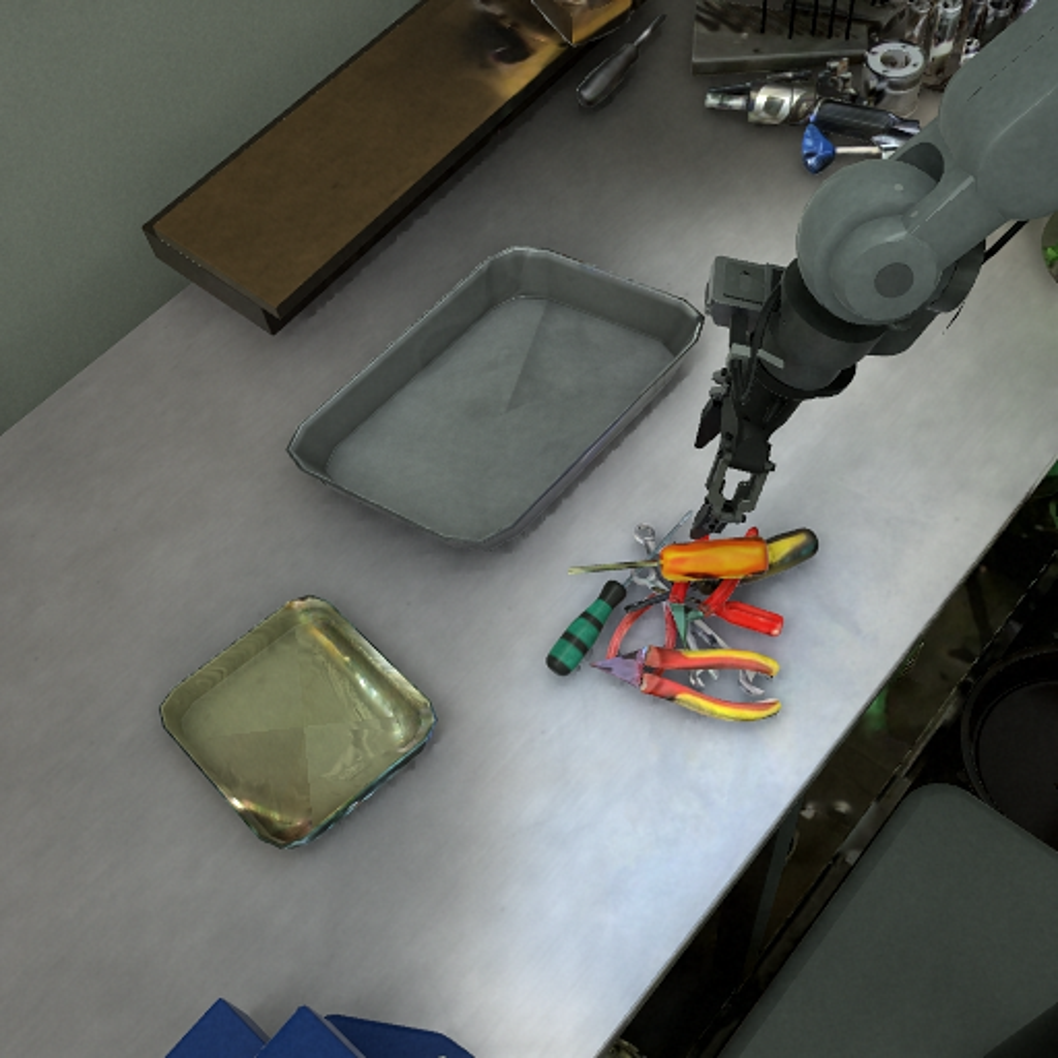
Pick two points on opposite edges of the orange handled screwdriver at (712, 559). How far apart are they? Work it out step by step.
Physical size ≈ 9.1 cm
Opposite edges: (659, 564), (768, 554)
Size in the image = √((768 − 659)² + (564 − 554)²) = 109 px
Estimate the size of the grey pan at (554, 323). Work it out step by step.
Physical size ≈ 34.3 cm
Opposite edges: (378, 511), (615, 273)
Size in the image = √((615 − 378)² + (511 − 273)²) = 336 px
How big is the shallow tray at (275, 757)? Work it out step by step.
Physical size ≈ 17.6 cm
Opposite edges: (215, 788), (379, 651)
Size in the image = √((379 − 215)² + (788 − 651)²) = 214 px
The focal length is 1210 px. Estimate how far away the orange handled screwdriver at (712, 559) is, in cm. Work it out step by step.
Depth = focal length × physical size ÷ size in the image = 1210 × 9.1 ÷ 109 = 101.0 cm
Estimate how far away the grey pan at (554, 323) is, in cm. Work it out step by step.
Depth = focal length × physical size ÷ size in the image = 1210 × 34.3 ÷ 336 = 123.5 cm
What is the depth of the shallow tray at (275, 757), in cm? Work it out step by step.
Depth = focal length × physical size ÷ size in the image = 1210 × 17.6 ÷ 214 = 99.5 cm
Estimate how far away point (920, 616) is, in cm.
104.7
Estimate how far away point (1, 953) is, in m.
0.96
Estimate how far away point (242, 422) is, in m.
1.23
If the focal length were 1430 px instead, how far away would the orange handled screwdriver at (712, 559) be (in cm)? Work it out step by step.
Depth = focal length × physical size ÷ size in the image = 1430 × 9.1 ÷ 109 = 119.4 cm
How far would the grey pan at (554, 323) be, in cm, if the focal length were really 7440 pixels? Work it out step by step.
Depth = focal length × physical size ÷ size in the image = 7440 × 34.3 ÷ 336 = 759.5 cm
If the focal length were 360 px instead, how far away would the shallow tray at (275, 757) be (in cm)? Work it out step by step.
Depth = focal length × physical size ÷ size in the image = 360 × 17.6 ÷ 214 = 29.6 cm
